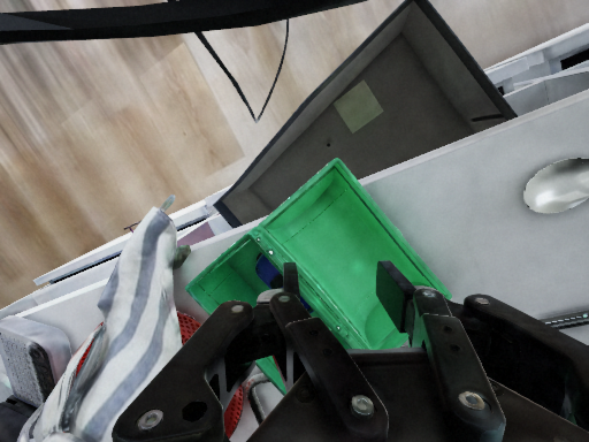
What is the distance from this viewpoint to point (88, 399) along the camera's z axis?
0.878 feet

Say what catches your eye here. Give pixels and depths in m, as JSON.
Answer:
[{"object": "note", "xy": [353, 113], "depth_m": 0.399}, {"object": "teaspoon", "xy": [563, 178], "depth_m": 0.199}]

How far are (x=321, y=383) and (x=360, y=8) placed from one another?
84.6 cm

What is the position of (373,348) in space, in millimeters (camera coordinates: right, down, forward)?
(61, 99, 224)

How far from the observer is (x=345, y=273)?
0.802 ft

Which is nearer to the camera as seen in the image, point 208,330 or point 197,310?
point 208,330

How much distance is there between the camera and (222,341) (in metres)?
0.093

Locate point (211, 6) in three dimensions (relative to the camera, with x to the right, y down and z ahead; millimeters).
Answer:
(-13, -33, 45)

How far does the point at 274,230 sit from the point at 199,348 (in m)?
0.140

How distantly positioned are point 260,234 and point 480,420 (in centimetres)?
15.5

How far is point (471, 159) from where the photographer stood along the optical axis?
209 mm

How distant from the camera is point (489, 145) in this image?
0.204 meters

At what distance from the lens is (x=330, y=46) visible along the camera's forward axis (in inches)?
28.94

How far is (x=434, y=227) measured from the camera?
0.756ft

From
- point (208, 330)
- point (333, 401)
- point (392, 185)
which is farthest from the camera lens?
point (392, 185)

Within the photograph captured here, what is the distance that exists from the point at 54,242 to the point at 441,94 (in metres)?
1.443

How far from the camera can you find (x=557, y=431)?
2.58 inches
